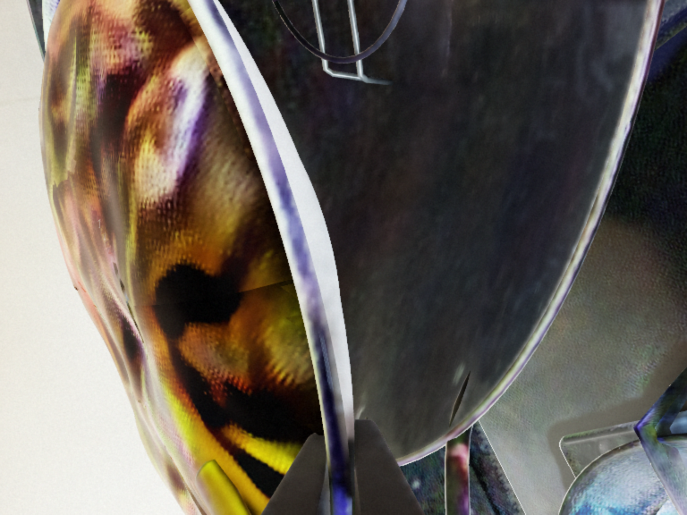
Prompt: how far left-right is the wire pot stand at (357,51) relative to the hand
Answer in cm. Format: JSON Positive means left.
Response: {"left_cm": -0.3}

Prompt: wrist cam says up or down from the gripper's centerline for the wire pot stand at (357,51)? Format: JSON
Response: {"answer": "up"}

